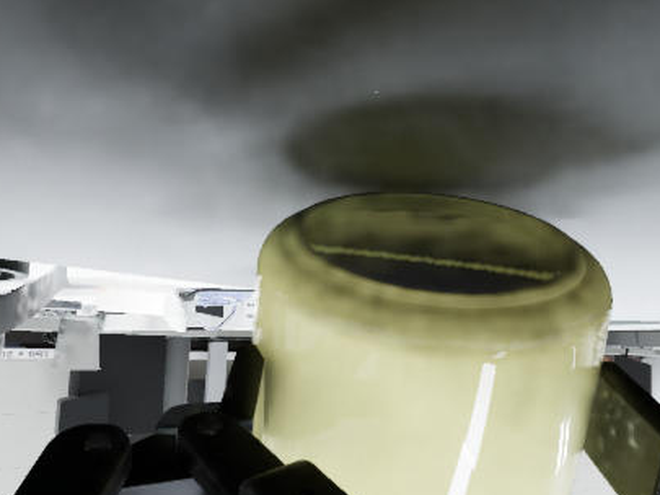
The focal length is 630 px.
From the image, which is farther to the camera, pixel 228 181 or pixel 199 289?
pixel 199 289

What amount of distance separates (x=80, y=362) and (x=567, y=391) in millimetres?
1217

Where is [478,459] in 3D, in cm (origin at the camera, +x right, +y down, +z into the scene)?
(3.0, 4.3, 12.7)

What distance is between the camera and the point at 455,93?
0.386 feet

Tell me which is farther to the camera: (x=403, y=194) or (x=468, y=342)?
(x=403, y=194)

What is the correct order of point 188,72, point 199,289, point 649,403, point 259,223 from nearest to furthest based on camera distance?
point 188,72, point 649,403, point 259,223, point 199,289

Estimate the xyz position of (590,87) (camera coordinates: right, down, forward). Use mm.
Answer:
(46, -28, 114)

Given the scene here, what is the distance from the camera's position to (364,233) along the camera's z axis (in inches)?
6.32

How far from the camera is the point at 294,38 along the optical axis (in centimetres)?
9.7

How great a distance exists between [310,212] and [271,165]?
0.016m

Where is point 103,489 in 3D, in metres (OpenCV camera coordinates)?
(-0.034, 0.037, 0.093)

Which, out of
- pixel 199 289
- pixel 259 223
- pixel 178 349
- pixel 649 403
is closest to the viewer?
pixel 649 403

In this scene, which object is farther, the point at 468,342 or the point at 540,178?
the point at 540,178

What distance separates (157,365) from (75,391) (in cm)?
23.2

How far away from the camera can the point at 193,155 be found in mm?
159

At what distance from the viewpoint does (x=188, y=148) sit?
154mm

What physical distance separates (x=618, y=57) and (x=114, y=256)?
12.35 inches

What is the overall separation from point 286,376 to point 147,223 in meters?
0.140

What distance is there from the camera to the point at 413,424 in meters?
0.125

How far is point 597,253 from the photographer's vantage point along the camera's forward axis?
304 millimetres

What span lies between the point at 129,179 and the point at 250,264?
202 millimetres

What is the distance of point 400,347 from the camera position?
12.0 centimetres

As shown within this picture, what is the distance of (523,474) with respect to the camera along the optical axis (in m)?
0.132
